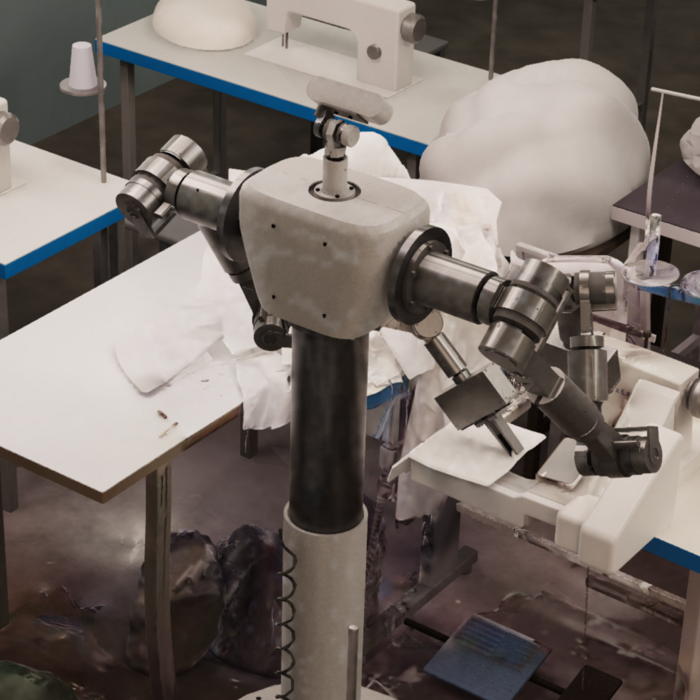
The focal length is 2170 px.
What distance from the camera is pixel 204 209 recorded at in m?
3.903

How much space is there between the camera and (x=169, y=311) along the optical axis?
494.1cm

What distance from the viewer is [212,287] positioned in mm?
4925

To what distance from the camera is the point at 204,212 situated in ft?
12.816

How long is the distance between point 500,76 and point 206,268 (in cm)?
121.5

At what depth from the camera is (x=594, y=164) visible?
5.530m

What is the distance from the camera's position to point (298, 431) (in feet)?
12.977

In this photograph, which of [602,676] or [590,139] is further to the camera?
[590,139]

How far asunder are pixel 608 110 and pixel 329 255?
2.055 metres

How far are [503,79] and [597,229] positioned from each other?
0.497m

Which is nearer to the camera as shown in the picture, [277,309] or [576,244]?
[277,309]

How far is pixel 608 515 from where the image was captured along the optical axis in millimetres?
4116

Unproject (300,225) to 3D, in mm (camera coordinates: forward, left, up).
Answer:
(3705, 84, 212)

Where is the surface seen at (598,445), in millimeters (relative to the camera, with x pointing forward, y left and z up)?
(3797, -435, -167)

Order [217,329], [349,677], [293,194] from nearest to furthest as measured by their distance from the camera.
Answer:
[349,677]
[293,194]
[217,329]

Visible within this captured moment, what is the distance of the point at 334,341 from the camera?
12.575 feet

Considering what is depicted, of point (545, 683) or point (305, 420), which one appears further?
point (545, 683)

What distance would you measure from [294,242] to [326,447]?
423mm

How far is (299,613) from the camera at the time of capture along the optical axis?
4131 mm

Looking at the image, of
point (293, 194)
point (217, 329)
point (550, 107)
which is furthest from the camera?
point (550, 107)

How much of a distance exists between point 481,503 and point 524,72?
173.0cm

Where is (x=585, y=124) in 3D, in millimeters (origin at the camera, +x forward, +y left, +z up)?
(5540, -602, 576)

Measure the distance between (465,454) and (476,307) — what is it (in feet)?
2.760
